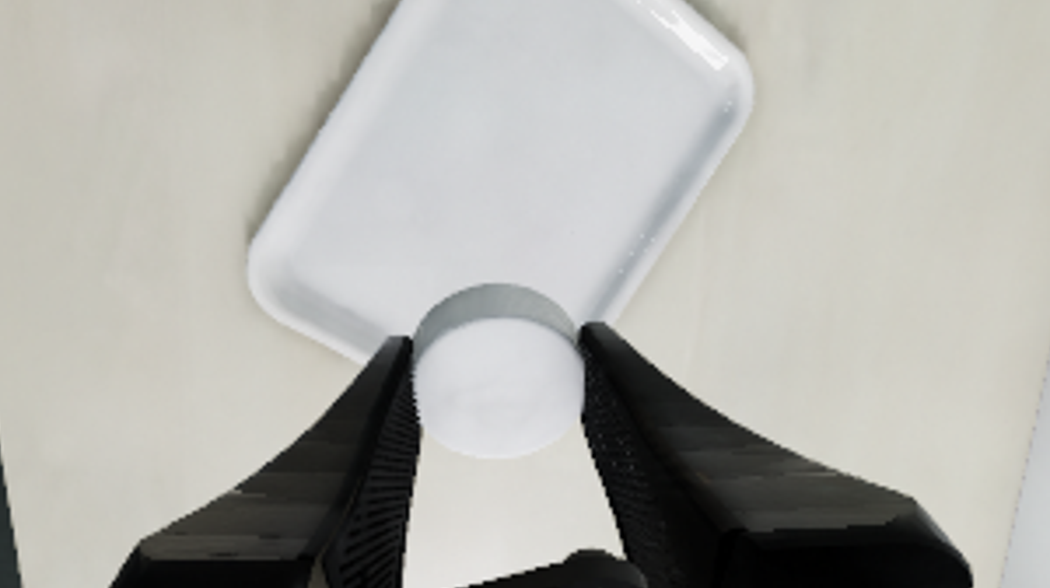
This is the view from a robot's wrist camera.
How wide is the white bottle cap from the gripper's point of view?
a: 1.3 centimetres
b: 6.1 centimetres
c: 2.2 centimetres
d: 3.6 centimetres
d
